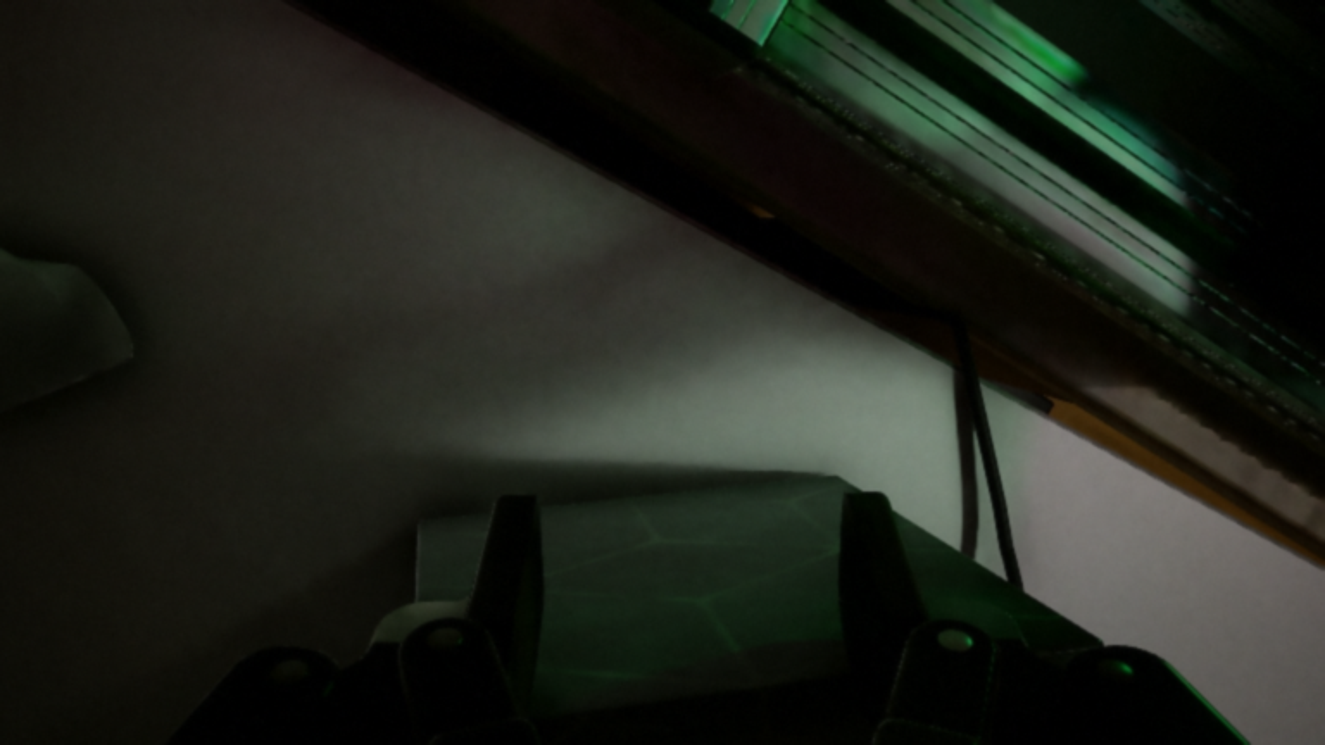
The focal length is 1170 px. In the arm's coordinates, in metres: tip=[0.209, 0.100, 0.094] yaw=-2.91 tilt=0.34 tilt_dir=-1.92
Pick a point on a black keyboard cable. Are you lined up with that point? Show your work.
Black keyboard cable: pixel (1011, 569)
Going straight down, the gripper lands at: (602, 429)
Offset right in the image ≈ 0.107 m
Offset up in the image ≈ -0.040 m
Image right, in the arm's axes = (cos(yaw), sin(yaw)) = (cos(-2.91), sin(-2.91)) = (-0.973, -0.230)
Image up, in the arm's axes = (-sin(yaw), cos(yaw)) = (0.230, -0.973)
Move = offset right × image right + offset up × image up = 0.107 × (-0.973, -0.230) + (-0.040) × (0.230, -0.973) = (-0.113, 0.014) m
New position = tip + move = (0.209, 0.100) + (-0.113, 0.014) = (0.096, 0.114) m
Distance to move = √((-0.113)² + 0.014²) = 0.114 m
Lined up (within 0.02 m)? 0.114 ≥ 0.02, so no
